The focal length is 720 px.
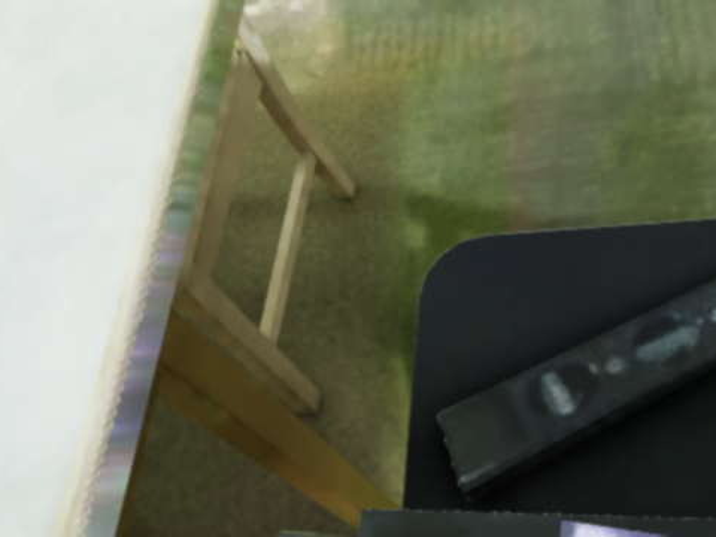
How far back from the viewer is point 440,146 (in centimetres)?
136.3

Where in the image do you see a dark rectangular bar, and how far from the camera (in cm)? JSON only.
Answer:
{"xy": [564, 403], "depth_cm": 30.0}

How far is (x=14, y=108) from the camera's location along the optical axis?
50.3cm

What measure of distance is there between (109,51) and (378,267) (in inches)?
31.67

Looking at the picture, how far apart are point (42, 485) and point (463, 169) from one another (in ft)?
3.524

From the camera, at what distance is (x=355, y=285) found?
126.2 centimetres

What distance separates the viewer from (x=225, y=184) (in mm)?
933

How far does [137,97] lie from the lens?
0.467 metres

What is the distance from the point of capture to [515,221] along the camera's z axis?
1227 mm

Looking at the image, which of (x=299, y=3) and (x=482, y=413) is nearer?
(x=482, y=413)

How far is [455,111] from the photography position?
1.398 meters

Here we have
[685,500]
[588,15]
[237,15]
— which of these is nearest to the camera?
[685,500]

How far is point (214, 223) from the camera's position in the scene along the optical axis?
90.3 cm

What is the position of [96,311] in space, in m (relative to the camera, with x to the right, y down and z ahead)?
(-0.137, 0.022, 0.385)

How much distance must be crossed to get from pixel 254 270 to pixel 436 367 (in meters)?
1.031

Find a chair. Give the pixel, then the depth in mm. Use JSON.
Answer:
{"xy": [217, 187], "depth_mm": 912}

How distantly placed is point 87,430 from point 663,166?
109.0cm

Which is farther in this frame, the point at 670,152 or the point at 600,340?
the point at 670,152

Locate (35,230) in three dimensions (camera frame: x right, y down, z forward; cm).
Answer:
(-18.8, -2.2, 43.2)
